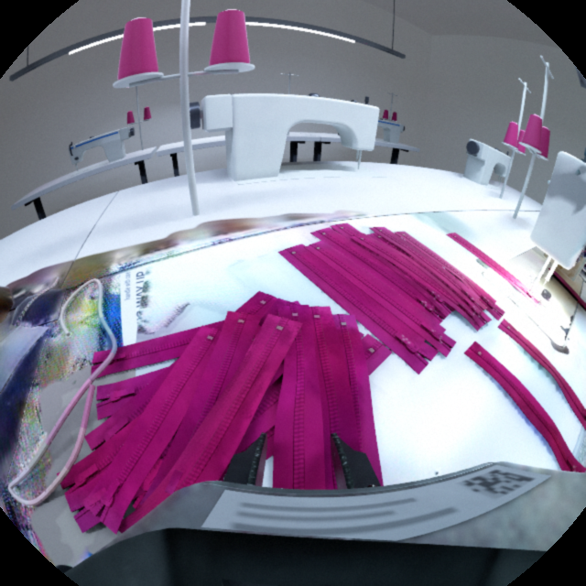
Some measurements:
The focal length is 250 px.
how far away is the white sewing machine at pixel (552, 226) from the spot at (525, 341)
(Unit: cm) 17.7 cm.
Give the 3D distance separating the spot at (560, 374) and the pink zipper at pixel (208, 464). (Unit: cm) 37.9 cm.
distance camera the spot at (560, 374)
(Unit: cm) 16.4 cm.
